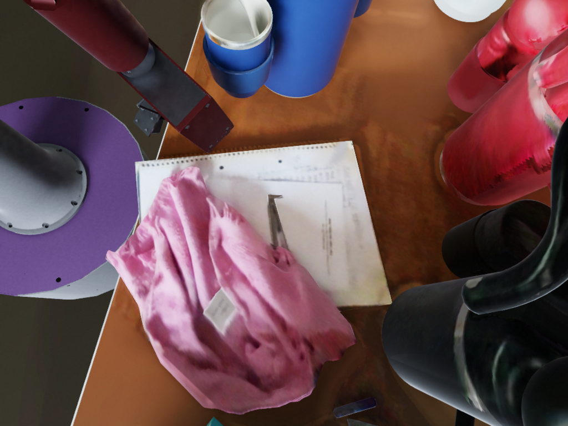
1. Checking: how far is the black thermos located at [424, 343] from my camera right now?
around 0.311 m
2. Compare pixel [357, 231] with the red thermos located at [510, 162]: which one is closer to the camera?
the red thermos located at [510, 162]
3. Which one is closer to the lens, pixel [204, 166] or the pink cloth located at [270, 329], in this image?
the pink cloth located at [270, 329]
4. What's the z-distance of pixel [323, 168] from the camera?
around 0.487 m
